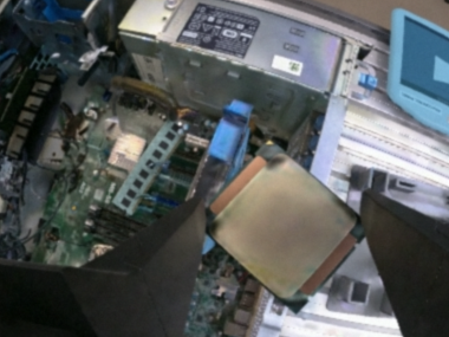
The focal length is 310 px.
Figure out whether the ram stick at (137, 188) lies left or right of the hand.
left
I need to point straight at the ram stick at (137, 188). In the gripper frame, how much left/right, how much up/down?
162 mm to the left, then 106 mm down
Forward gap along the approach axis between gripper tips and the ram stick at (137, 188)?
228 mm
